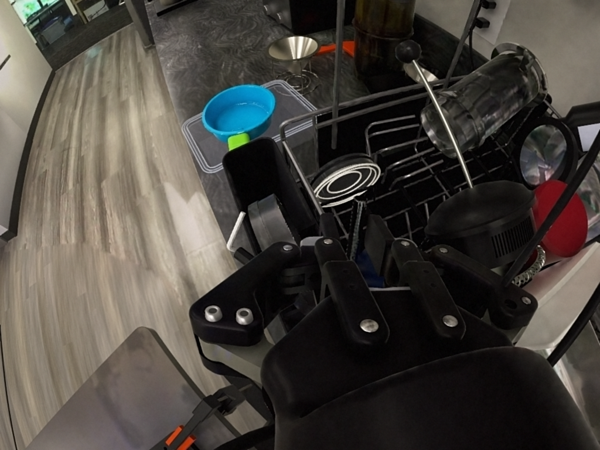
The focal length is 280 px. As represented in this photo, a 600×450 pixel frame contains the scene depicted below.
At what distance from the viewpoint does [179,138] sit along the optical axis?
160.1cm

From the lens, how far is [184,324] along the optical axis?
1119mm

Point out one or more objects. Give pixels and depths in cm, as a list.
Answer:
- utensil [356, 232]: 16.8 cm
- metal coffee dripper [286, 47]: 49.2 cm
- glass press [498, 82]: 22.5 cm
- blue toy pan [238, 120]: 43.6 cm

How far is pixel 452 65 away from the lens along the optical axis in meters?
0.260

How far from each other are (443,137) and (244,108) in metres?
0.324

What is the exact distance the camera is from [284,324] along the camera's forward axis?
201 millimetres

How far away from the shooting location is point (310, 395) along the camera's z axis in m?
0.058

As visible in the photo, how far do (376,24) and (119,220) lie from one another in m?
1.566

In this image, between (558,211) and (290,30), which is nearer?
(558,211)

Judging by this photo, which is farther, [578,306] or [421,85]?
[421,85]

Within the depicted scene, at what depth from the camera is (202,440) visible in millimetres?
284

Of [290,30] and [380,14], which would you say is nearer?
[380,14]

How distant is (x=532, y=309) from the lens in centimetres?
7.9

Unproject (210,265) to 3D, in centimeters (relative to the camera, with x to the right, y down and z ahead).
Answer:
(-40.9, 18.6, 123.1)

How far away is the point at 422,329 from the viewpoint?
0.078 m

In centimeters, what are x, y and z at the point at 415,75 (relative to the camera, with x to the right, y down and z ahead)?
(22.2, -28.6, 45.4)

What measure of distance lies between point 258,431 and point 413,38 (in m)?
0.762

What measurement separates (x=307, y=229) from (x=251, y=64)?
54.1 centimetres
